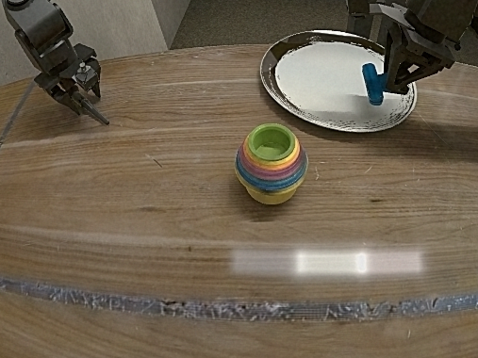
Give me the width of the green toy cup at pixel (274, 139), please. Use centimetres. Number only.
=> 4.9
